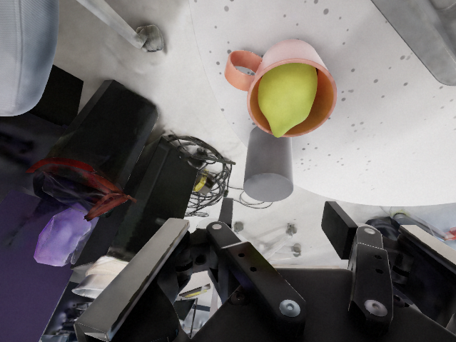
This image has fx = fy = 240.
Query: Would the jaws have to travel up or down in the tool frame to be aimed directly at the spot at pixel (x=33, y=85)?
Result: Up
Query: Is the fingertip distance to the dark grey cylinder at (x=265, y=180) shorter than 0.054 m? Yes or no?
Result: Yes
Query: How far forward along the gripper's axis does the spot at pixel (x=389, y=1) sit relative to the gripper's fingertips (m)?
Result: About 0.017 m
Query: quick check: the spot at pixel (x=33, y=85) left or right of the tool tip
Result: Left
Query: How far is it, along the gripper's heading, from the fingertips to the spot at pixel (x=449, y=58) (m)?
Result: About 0.028 m
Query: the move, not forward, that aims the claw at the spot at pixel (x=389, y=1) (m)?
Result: Right: 0.064 m, up: 0.126 m
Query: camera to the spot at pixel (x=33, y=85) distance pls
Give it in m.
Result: About 0.337 m
